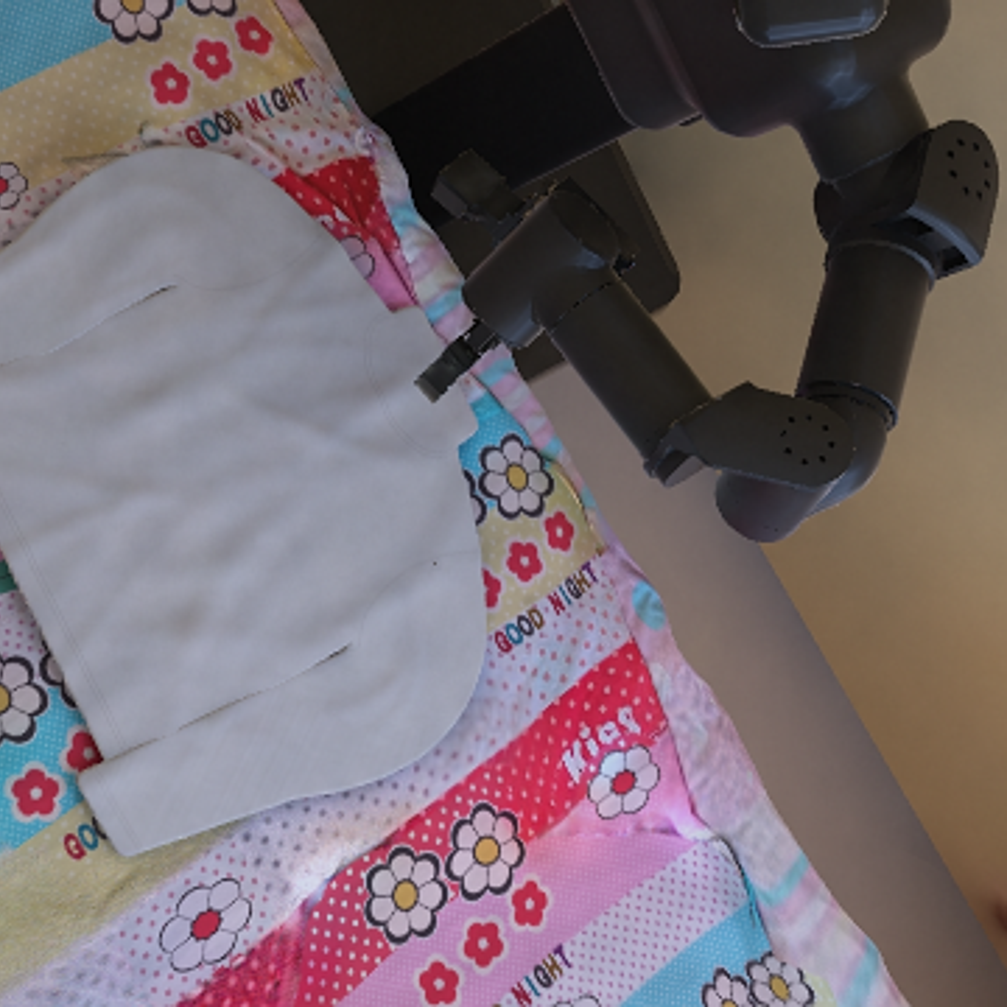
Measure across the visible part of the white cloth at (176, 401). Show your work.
True size: about 61.8 cm
Edge pixels: (68, 187), (368, 783)
Size in the image = sqrt((368 - 68)^2 + (783 - 187)^2) = 667 px
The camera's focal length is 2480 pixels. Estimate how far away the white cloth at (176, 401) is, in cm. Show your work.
Distance = focal length * true size / size in the image = 2480 * 61.8 / 667 = 229.8 cm
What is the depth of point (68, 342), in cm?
224.7
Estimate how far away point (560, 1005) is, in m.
2.401
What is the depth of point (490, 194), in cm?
215.5
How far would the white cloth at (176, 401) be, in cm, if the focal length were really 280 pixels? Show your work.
Distance = focal length * true size / size in the image = 280 * 61.8 / 667 = 25.9 cm
